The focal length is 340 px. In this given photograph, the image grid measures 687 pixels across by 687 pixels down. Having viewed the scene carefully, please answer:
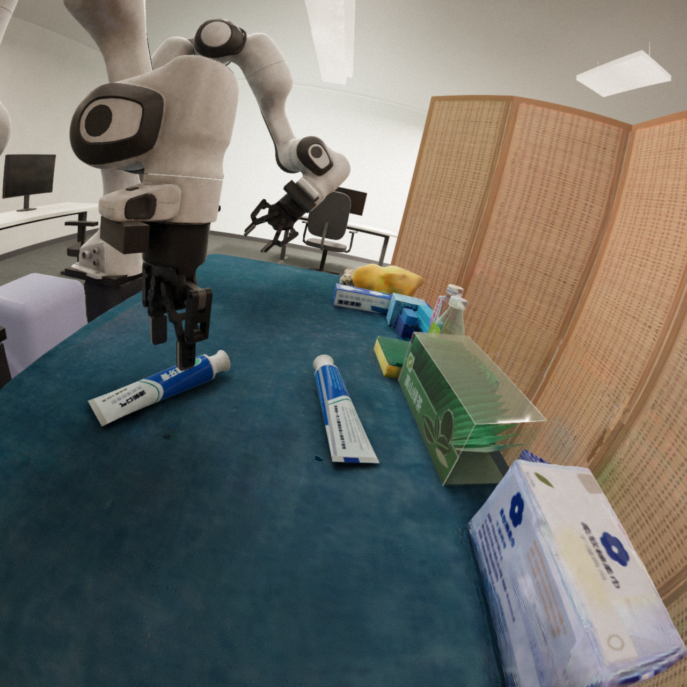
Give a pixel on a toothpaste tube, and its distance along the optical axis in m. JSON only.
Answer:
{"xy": [107, 405], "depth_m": 0.329}

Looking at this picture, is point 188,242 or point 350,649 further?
point 188,242

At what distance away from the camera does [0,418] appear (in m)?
0.25

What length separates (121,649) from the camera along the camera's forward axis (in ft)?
0.41

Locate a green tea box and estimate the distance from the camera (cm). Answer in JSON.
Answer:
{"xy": [474, 384], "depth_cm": 39.7}

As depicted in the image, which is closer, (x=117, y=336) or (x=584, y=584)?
(x=584, y=584)

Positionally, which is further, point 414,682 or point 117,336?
point 117,336

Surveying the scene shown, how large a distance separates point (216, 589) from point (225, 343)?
1.385 feet

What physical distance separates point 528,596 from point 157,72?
55.3 centimetres

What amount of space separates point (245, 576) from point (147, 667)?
0.11 metres

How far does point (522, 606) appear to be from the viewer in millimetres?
175

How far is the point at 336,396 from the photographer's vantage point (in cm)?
43.7

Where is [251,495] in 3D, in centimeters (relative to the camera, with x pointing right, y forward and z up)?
(-8.7, 29.4, -14.5)

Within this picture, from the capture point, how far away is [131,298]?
0.64 meters

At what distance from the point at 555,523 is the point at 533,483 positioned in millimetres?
44

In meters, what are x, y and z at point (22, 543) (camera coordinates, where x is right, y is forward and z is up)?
(-0.265, 0.154, -0.165)

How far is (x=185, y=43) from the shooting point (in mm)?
506

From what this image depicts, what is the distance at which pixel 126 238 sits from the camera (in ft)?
0.81

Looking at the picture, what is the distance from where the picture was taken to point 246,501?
286 mm
